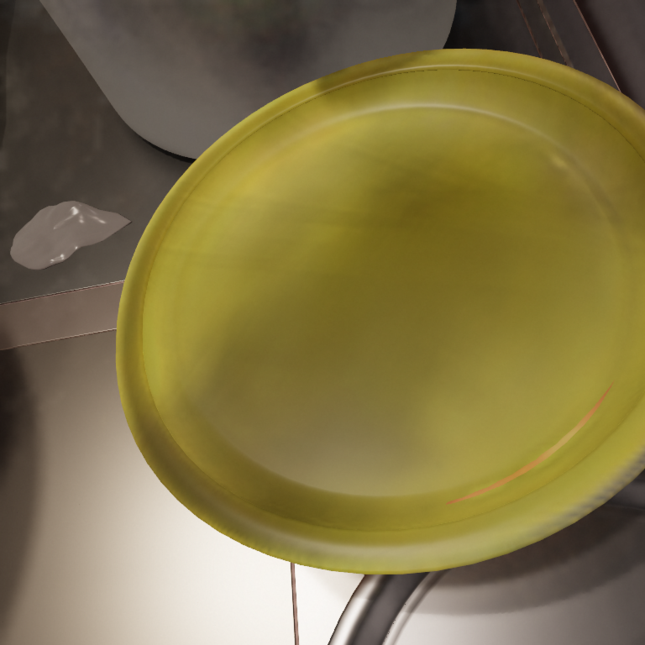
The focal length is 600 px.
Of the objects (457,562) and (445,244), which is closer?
(457,562)

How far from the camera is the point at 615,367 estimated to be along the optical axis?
22.4 cm

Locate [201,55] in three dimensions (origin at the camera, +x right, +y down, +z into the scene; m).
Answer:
(-0.078, -0.172, 0.391)

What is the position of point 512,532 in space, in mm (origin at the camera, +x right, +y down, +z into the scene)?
(59, 65, 188)

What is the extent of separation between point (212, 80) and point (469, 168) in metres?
0.208

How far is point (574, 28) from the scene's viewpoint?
491 millimetres

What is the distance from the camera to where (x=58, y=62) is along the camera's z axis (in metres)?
0.617

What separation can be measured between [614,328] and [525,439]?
0.056 m

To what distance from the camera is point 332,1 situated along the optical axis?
377mm

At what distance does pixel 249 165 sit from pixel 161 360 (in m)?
0.119

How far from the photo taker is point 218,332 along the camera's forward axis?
27.9cm

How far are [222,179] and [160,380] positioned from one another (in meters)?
0.117

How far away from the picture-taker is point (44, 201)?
517 millimetres

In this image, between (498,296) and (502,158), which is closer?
(498,296)

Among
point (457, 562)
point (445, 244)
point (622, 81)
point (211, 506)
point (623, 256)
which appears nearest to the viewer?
point (457, 562)

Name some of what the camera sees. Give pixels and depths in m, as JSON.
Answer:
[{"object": "yellow plate", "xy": [547, 454], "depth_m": 0.214}, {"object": "small translucent plastic scrap", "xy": [50, 241], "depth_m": 0.475}]

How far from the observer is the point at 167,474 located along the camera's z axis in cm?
23.6

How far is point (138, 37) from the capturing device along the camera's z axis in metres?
0.387
